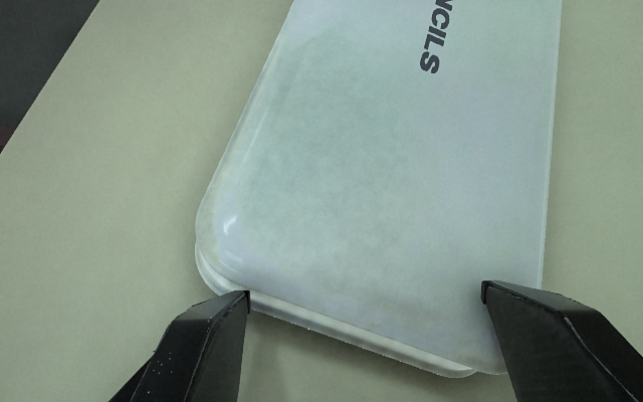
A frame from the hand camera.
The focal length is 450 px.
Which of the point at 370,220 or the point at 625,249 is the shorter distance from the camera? the point at 370,220
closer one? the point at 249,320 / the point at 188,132 the point at 249,320
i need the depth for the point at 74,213 124 millimetres
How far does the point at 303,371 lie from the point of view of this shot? 118 millimetres
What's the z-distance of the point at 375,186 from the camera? 110 millimetres
